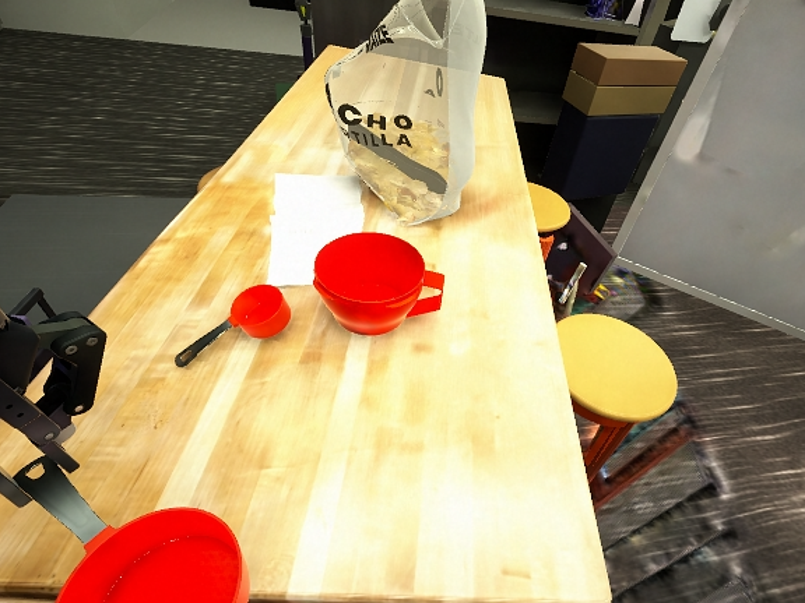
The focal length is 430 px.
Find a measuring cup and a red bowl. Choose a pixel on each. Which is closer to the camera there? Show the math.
Measuring cup: at (266, 309), depth ≈ 54.8 cm
Red bowl: at (386, 278), depth ≈ 61.6 cm
Depths: 54.8 < 61.6
Closer to the camera: measuring cup
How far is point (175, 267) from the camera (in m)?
0.59
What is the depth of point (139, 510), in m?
0.38
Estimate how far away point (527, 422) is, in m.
0.50
